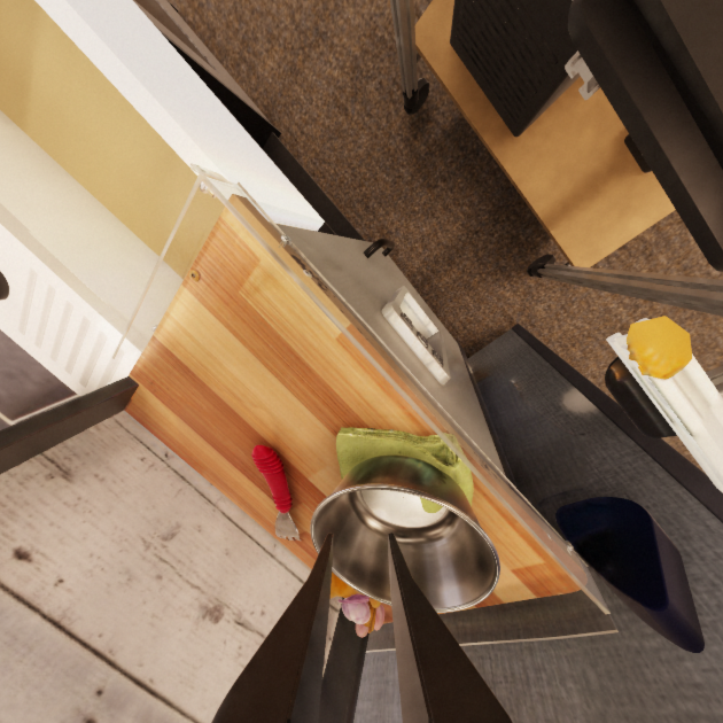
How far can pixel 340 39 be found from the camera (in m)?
0.498

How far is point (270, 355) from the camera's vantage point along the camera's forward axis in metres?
0.188

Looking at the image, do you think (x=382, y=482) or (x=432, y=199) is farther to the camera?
(x=432, y=199)

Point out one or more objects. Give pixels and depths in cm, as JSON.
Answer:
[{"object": "fork", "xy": [278, 482], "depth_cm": 22.8}]

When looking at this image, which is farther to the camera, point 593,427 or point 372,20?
point 372,20

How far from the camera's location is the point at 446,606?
0.558 feet

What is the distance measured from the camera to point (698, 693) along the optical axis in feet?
0.523

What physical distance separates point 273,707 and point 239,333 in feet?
0.583

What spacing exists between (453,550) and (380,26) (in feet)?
2.728

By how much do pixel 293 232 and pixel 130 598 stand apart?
0.306 m

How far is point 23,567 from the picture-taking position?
16.7 centimetres

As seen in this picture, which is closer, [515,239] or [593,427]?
[593,427]

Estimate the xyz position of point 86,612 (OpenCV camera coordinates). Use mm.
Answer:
(-188, 172, 173)

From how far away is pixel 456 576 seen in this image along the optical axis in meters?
0.176

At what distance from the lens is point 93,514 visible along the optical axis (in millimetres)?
201

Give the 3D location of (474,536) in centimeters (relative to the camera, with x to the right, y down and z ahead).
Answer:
(7.7, 11.8, 16.8)

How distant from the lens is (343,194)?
60.1cm

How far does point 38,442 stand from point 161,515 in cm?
10.7
